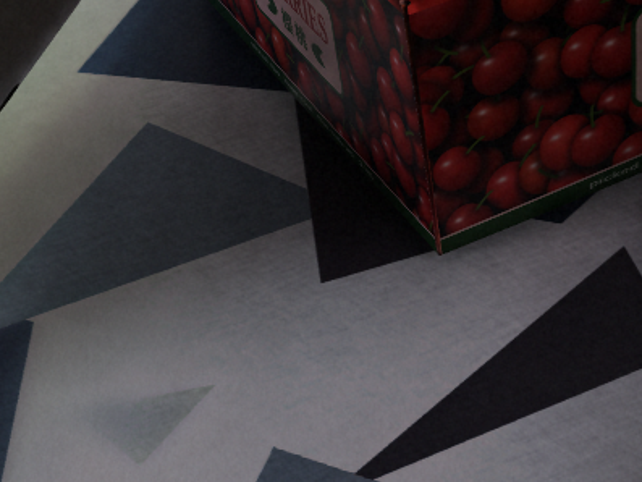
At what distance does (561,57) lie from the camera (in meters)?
0.674

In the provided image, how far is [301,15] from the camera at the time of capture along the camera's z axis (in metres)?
0.739

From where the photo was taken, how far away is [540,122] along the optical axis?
0.689 metres

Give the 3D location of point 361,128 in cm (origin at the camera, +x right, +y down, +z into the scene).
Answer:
(1.7, -4.6, 72.9)

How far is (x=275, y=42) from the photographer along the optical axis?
0.788 meters

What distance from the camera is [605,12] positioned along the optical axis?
67.0cm

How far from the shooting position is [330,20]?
708 mm

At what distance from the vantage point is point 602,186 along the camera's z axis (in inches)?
28.63

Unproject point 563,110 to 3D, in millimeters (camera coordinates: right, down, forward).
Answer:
(94, -50, 691)

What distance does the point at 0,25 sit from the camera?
14.24 inches

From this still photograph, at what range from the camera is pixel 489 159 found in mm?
689
